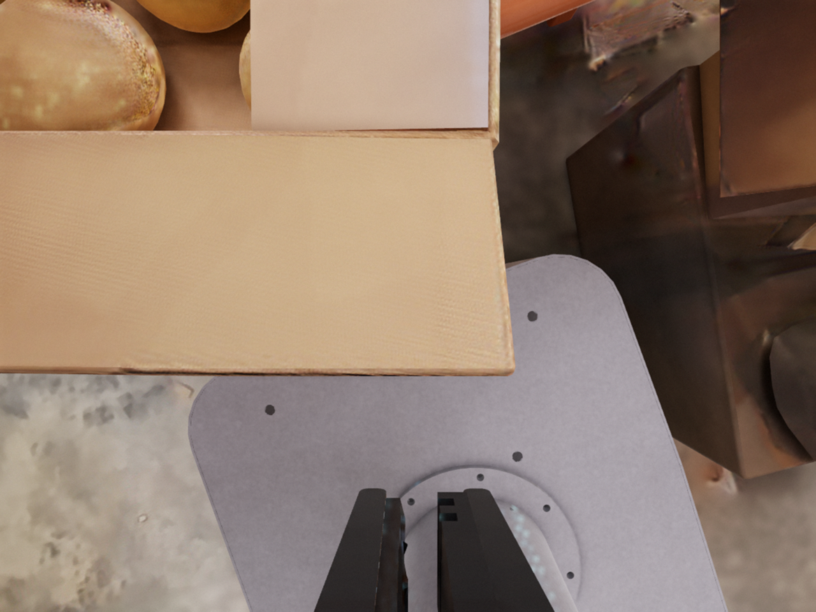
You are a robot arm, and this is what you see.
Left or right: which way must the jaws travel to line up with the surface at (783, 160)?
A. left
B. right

B. right

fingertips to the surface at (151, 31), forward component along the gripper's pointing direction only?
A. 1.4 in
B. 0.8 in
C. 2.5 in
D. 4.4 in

D. 4.4 in

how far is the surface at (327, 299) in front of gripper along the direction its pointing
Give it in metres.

0.025 m

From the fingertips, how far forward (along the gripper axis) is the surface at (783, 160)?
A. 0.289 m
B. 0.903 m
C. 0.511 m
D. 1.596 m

A. 0.289 m

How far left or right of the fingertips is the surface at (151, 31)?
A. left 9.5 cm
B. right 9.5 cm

A. left 9.5 cm

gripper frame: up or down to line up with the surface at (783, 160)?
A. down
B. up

B. up

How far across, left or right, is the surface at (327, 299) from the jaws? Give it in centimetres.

left 1.7 cm

